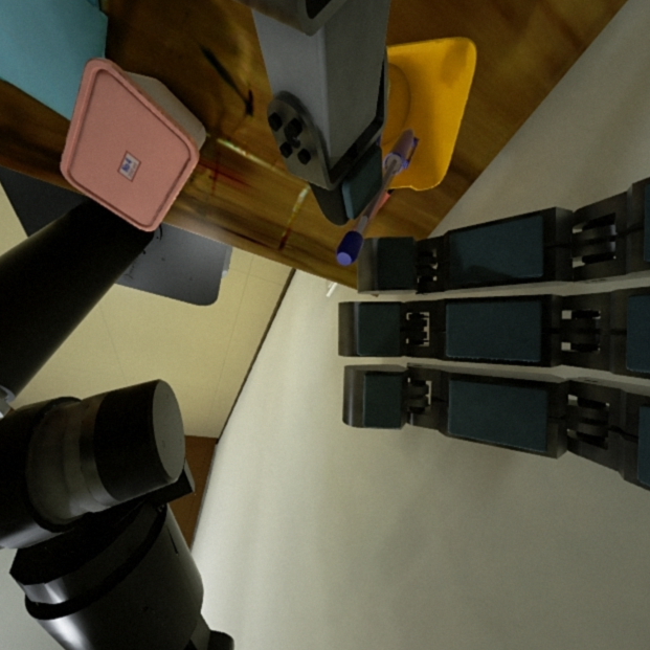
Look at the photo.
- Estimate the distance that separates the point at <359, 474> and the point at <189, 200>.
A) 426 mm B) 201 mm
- A
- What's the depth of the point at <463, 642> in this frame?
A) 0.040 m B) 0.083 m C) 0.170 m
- C
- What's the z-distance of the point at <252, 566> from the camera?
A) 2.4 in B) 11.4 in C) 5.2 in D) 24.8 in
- D
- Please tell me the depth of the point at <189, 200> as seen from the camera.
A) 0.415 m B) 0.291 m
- B
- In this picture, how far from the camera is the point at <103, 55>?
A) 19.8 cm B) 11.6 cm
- A
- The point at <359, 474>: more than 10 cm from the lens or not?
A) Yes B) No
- A
